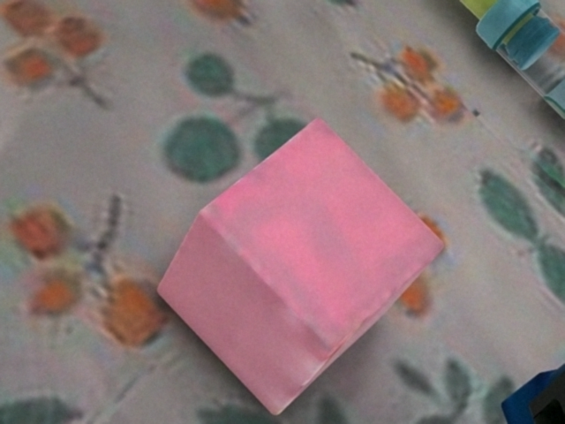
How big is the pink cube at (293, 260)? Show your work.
Real size ≈ 9.5 cm
Edges: (206, 344), (380, 178)
Size in the image = √((380 − 206)² + (344 − 178)²) = 240 px
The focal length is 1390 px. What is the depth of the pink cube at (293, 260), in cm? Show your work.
Distance from the camera = focal length × real size ÷ size in the image = 1390 × 9.5 ÷ 240 = 55.0 cm
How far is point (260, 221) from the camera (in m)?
0.51
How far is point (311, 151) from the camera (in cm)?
53.2
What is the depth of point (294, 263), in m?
0.51
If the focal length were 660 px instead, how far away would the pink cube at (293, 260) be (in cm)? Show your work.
Distance from the camera = focal length × real size ÷ size in the image = 660 × 9.5 ÷ 240 = 26.1 cm
